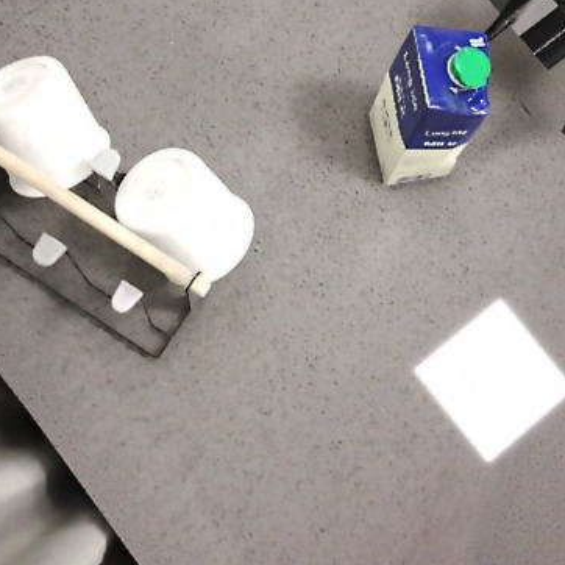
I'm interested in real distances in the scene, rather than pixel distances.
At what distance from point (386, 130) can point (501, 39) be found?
0.198 m

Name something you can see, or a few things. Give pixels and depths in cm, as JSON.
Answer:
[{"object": "blue white milk carton", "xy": [437, 111], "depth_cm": 74.2}]

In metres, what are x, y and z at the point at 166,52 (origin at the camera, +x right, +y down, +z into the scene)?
(-0.119, -0.235, 0.936)

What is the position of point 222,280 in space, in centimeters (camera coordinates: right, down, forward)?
(-5.9, -0.2, 91.0)

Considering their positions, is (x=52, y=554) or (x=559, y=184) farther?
(x=559, y=184)

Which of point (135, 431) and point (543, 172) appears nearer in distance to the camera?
point (135, 431)

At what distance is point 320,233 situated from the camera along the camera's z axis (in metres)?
0.924

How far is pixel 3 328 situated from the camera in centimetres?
88.7

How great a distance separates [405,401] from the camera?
35.80 inches

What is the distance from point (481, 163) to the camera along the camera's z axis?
94.8cm

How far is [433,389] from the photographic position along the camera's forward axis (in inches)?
35.95

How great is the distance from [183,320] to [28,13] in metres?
0.352

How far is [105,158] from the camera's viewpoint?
752 mm

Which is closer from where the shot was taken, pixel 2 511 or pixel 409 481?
pixel 2 511

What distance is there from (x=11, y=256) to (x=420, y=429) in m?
0.431

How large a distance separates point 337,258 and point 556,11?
1.082m

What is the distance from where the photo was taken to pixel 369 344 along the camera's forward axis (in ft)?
2.998

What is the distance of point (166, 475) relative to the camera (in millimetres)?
881
